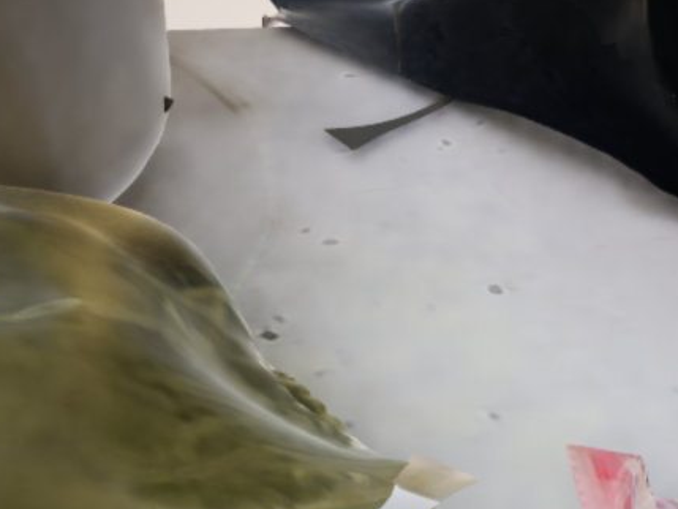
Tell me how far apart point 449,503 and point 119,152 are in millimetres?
158

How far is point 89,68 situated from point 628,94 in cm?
19.2

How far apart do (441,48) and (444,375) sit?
0.201 metres

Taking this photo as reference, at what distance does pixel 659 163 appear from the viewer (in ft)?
1.248

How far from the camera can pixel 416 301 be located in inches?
13.05

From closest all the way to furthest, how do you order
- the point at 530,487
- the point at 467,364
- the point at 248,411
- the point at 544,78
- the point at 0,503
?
the point at 0,503 < the point at 248,411 < the point at 530,487 < the point at 467,364 < the point at 544,78

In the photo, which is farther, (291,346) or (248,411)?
(291,346)

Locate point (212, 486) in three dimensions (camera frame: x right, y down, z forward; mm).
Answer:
(-22, 41, 187)

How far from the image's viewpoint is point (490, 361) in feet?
1.007

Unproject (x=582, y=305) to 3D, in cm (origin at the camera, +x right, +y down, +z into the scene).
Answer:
(7.7, 1.6, 32.9)

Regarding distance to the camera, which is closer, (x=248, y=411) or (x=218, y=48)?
(x=248, y=411)

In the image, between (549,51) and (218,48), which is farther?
(218,48)

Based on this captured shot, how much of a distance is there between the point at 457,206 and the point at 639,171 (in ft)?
0.230

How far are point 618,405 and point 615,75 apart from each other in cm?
14.5

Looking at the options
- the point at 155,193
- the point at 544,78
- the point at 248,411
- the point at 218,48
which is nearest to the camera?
the point at 248,411

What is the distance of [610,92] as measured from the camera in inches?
15.34

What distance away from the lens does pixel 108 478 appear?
7.07 inches

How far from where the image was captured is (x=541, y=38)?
424mm

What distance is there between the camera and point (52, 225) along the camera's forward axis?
253 mm

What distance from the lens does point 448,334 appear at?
1.042 feet

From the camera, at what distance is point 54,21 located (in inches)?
11.71

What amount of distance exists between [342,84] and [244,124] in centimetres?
5.5

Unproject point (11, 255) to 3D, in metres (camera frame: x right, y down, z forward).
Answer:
(-0.072, 0.000, 0.233)
